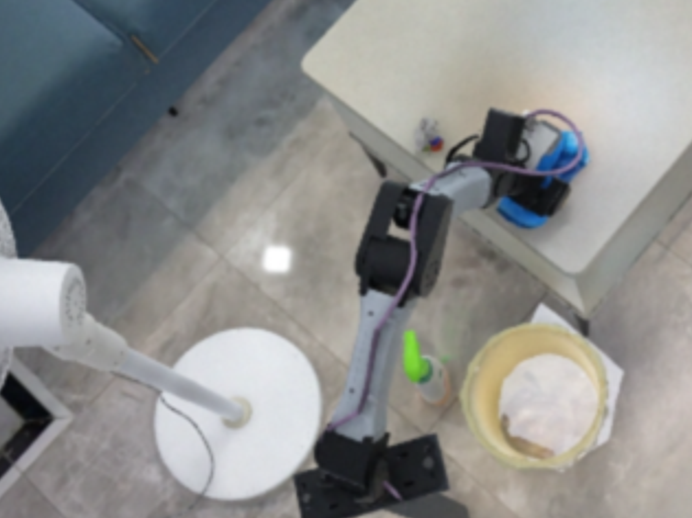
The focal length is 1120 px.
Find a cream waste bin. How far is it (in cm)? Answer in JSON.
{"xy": [484, 367], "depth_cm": 199.3}
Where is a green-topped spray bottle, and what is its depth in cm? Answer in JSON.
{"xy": [433, 387], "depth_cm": 213.0}
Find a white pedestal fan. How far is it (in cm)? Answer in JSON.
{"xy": [277, 400], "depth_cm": 225.8}
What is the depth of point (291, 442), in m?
2.231
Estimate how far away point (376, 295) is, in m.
1.379
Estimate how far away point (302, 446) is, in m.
2.226
